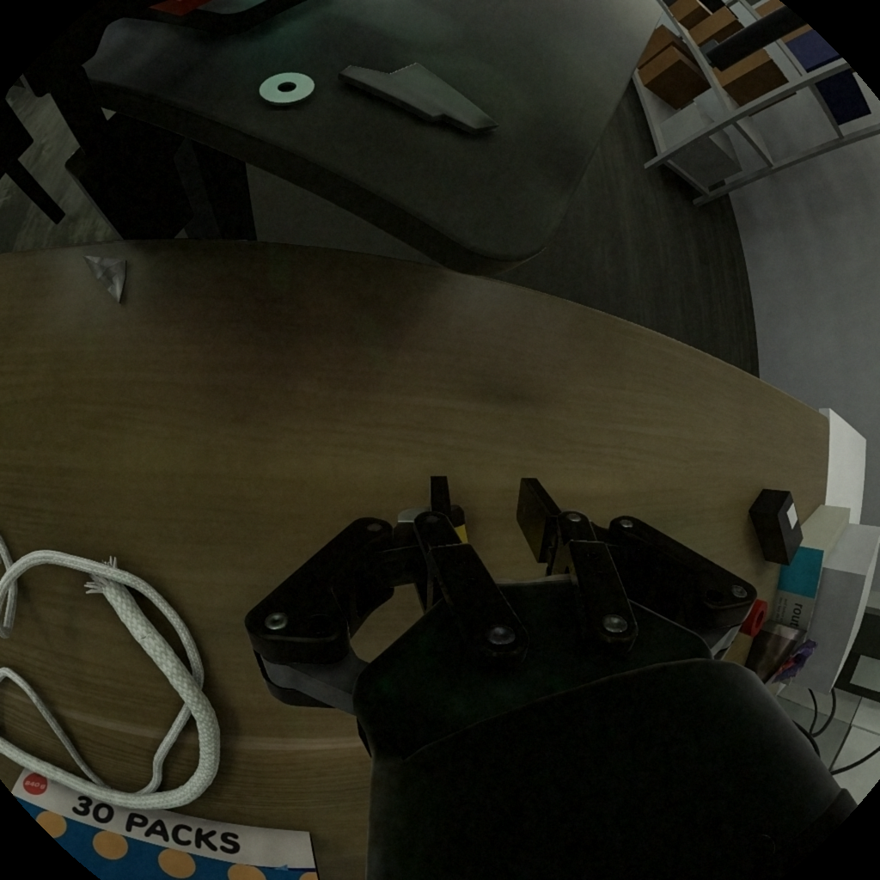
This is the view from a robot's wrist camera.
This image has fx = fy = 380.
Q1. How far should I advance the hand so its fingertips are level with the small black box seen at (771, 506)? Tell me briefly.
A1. Approximately 104 mm.

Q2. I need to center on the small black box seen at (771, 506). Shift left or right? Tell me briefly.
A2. Right.

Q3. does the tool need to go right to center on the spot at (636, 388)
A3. Yes.

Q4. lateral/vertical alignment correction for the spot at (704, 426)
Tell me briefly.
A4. Move 228 mm to the right and 0 mm up.

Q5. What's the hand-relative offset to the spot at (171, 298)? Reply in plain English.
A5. To get to the spot at (171, 298): 154 mm to the left, 98 mm up and 18 mm forward.

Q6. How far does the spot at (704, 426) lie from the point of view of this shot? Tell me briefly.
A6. Around 292 mm.

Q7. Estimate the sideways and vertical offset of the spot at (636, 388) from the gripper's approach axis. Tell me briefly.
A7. Shift 131 mm to the right and 35 mm up.

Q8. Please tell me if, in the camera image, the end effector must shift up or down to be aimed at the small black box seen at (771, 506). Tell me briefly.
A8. Camera frame says down.

